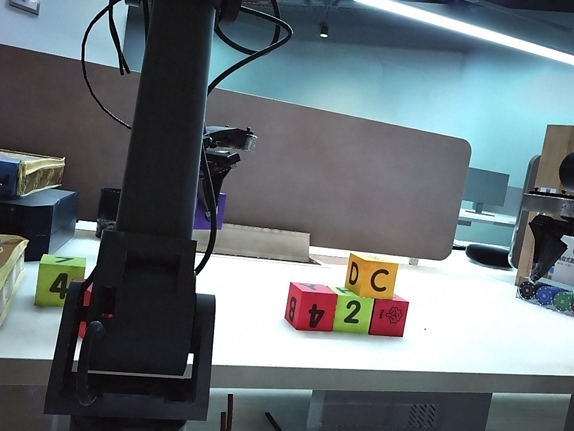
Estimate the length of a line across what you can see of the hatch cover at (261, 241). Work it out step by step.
Real size ≈ 6.8 cm
Edges: (260, 257), (263, 227)
Apparent size = √((263 − 260)² + (257 − 227)²) = 30 px
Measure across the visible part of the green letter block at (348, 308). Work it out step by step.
Real size ≈ 5.5 cm
Edges: (346, 332), (350, 291)
Apparent size = √((350 − 346)² + (332 − 291)²) = 41 px
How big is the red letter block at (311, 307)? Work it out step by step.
Real size ≈ 6.8 cm
Edges: (286, 303), (335, 311)
Apparent size = √((335 − 286)² + (311 − 303)²) = 50 px
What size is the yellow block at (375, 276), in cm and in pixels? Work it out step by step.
Real size ≈ 6.9 cm
Edges: (346, 272), (395, 280)
Apparent size = √((395 − 346)² + (280 − 272)²) = 50 px
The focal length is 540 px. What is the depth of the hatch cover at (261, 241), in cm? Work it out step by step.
Distance = focal length × real size ÷ apparent size = 540 × 6.8 ÷ 30 = 122.4 cm
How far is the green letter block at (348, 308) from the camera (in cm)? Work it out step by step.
Distance = focal length × real size ÷ apparent size = 540 × 5.5 ÷ 41 = 72.4 cm
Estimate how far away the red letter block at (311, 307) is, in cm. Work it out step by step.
Distance = focal length × real size ÷ apparent size = 540 × 6.8 ÷ 50 = 73.4 cm
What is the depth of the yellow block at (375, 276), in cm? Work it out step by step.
Distance = focal length × real size ÷ apparent size = 540 × 6.9 ÷ 50 = 74.5 cm
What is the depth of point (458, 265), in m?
1.55
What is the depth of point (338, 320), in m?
0.71
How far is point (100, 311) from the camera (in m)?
0.32
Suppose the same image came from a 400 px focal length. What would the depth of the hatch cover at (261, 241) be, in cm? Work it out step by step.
Distance = focal length × real size ÷ apparent size = 400 × 6.8 ÷ 30 = 90.7 cm
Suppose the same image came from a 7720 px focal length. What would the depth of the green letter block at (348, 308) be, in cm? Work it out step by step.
Distance = focal length × real size ÷ apparent size = 7720 × 5.5 ÷ 41 = 1035.6 cm
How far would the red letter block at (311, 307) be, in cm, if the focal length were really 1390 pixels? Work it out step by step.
Distance = focal length × real size ÷ apparent size = 1390 × 6.8 ÷ 50 = 189.0 cm
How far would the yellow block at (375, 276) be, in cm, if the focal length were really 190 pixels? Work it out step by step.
Distance = focal length × real size ÷ apparent size = 190 × 6.9 ÷ 50 = 26.2 cm
